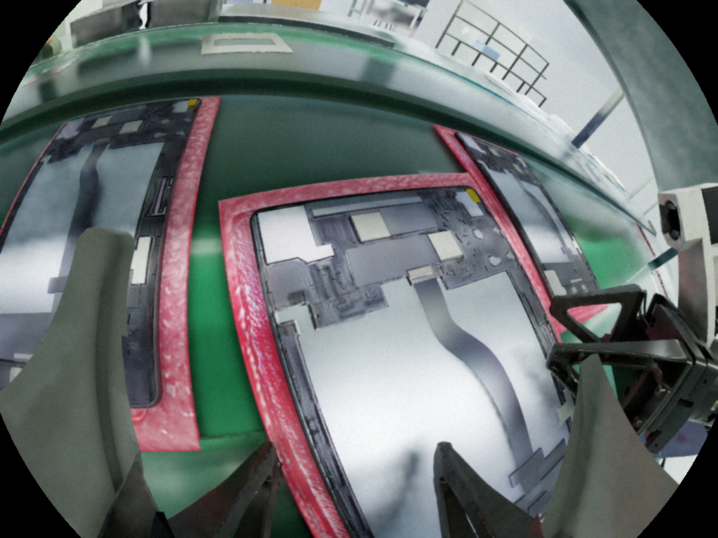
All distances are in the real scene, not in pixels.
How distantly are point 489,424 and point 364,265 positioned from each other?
0.106m

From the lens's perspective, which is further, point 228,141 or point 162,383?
point 228,141

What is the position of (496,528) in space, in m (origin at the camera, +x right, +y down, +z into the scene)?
(0.035, 0.065, 0.037)

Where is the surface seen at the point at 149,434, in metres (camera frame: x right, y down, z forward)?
(-0.091, 0.072, 0.075)

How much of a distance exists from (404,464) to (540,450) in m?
0.087

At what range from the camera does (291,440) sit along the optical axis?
0.308ft

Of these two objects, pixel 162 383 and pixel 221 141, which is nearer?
pixel 162 383

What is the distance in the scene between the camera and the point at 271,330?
0.114 m

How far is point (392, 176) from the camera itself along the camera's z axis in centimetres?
18.1

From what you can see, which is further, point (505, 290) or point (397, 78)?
point (397, 78)

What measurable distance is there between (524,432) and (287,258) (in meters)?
0.158

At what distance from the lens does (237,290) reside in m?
0.119

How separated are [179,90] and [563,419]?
0.425 metres

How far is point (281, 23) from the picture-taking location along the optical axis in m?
0.370

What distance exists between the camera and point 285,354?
10.6cm

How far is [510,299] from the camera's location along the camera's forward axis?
0.148m

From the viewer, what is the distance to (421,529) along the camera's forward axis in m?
0.078

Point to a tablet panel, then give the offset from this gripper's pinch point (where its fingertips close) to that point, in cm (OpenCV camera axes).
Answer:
(537,235), offset (19.7, -11.2, 15.7)
